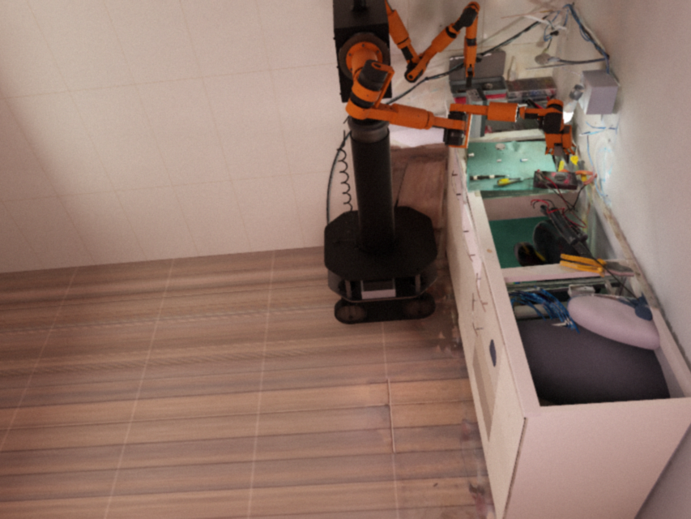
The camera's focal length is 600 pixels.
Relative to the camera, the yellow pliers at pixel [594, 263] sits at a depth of 1.91 m.
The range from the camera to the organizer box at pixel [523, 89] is 2.60 m.
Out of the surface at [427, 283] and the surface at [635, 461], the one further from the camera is the surface at [427, 283].
